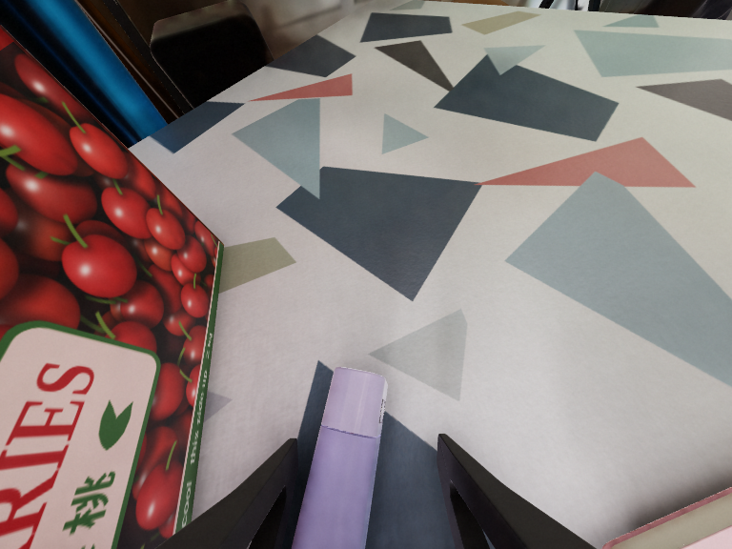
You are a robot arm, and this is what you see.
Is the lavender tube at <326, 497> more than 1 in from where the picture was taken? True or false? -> true
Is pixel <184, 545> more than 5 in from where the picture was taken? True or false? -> false
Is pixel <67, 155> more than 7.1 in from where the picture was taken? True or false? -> false
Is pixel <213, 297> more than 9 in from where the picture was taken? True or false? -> false
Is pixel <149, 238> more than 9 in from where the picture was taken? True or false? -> false
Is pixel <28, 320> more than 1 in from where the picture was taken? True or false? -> true
